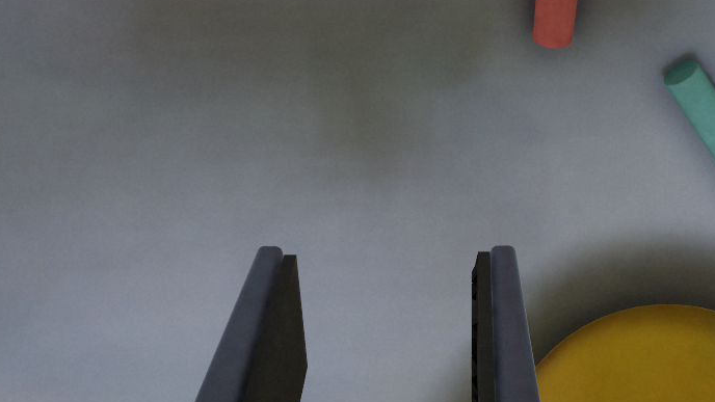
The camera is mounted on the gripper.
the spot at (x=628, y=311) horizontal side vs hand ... right
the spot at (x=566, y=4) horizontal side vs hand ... right
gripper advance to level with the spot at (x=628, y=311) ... 8 centimetres
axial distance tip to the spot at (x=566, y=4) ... 7 centimetres
